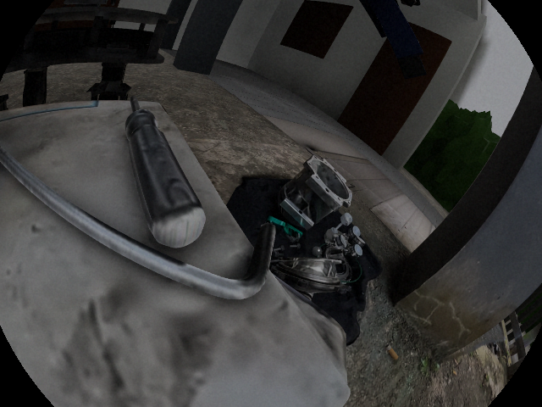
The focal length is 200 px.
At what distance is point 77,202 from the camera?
70mm

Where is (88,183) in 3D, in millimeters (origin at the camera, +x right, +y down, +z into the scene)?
(-100, -11, 80)

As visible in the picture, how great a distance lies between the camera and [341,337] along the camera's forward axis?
0.335 ft

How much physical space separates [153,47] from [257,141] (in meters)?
0.641

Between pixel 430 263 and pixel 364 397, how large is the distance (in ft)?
1.333

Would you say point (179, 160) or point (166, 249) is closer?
point (166, 249)

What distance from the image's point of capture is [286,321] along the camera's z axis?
0.262 feet

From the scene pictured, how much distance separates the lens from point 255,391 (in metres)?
0.051

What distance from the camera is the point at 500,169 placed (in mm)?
305

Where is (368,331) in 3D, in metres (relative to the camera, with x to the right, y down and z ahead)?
(0.224, 0.292, 0.369)

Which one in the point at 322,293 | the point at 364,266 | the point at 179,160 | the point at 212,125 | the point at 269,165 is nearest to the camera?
the point at 179,160

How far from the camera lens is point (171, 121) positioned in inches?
6.58

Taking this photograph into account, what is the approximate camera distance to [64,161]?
3.08 inches

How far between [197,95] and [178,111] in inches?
14.51

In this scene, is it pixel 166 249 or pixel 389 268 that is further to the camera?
pixel 389 268

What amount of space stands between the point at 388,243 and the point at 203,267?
2.659 ft

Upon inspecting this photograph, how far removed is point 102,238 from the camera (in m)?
0.061
